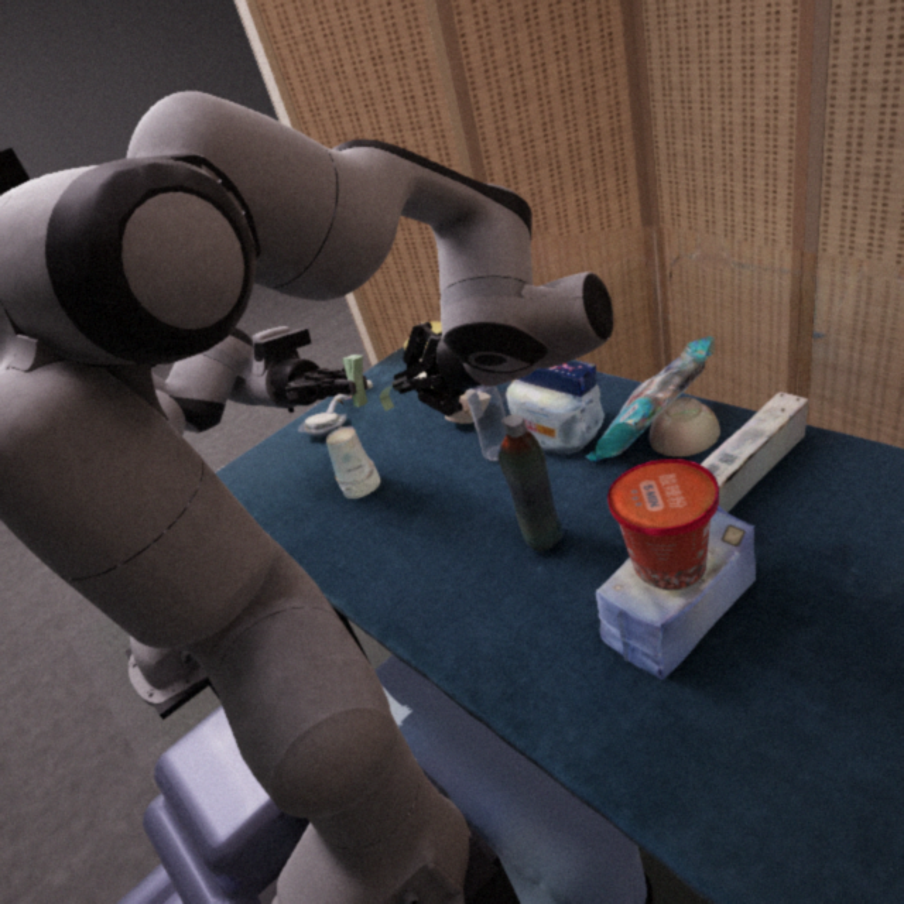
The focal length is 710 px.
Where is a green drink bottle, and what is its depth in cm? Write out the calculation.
Location: (524, 485)
Opposite edges: (511, 496), (550, 484)
Size in pixels = √((550 − 511)² + (496 − 484)²) = 41 px
Real size ≈ 6.0 cm
Depth = focal length × real size ÷ size in pixels = 710 × 6.0 ÷ 41 = 103.9 cm
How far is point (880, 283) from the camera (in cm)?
153.3
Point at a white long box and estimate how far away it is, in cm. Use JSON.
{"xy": [759, 448], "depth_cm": 102.2}
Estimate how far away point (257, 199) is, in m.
0.444
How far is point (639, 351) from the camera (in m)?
2.241
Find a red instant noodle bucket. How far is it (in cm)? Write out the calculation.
Location: (647, 558)
Opposite edges: (629, 557), (707, 554)
Size in pixels = √((707 − 629)² + (557 − 554)²) = 78 px
Real size ≈ 8.7 cm
Depth = focal length × real size ÷ size in pixels = 710 × 8.7 ÷ 78 = 79.2 cm
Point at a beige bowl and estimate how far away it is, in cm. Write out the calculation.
Location: (681, 431)
Opposite edges: (662, 453), (709, 406)
Size in pixels = √((709 − 662)² + (453 − 406)²) = 66 px
Real size ≈ 10.9 cm
Depth = focal length × real size ÷ size in pixels = 710 × 10.9 ÷ 66 = 117.3 cm
